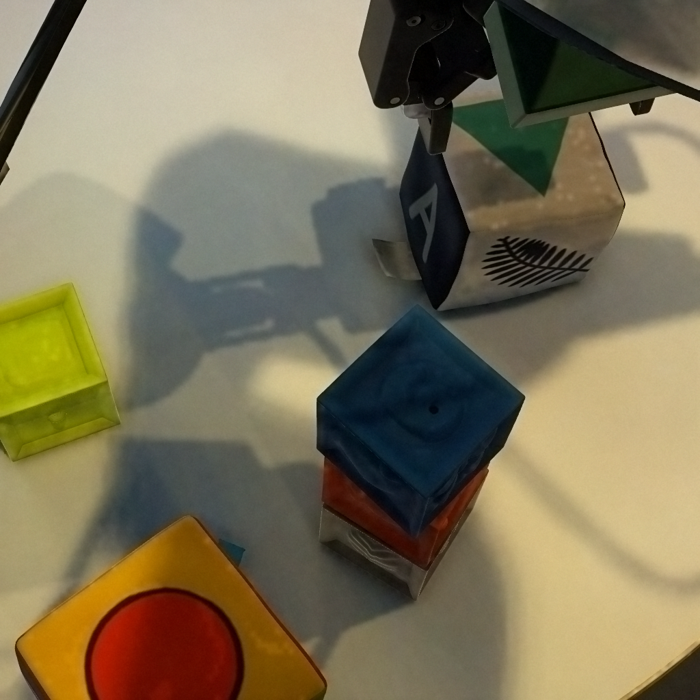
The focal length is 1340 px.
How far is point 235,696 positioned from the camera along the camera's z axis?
17.23 inches

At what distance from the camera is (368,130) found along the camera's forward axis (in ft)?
2.381

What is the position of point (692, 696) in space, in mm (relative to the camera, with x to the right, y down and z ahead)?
(342, 347, 1341)

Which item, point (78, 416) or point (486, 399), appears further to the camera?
point (78, 416)

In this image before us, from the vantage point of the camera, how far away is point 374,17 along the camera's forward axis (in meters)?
0.502

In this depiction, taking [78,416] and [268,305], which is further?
[268,305]

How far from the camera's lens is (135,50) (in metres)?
0.741

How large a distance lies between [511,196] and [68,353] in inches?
8.44

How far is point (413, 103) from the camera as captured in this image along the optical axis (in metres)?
0.537

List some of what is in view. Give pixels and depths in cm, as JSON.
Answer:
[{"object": "dark blue block", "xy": [447, 409], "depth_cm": 48.5}, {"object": "grey block", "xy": [379, 561], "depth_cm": 60.1}]

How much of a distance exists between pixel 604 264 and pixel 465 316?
0.081 m

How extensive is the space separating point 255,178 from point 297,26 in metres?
0.103

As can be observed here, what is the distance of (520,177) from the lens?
0.621 meters

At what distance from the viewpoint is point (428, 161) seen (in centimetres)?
65.0

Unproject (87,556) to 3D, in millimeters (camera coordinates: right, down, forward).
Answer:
(-121, 95, 618)

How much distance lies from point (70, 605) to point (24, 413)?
0.174 meters

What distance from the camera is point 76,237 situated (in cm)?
68.9

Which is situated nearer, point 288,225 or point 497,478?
point 497,478
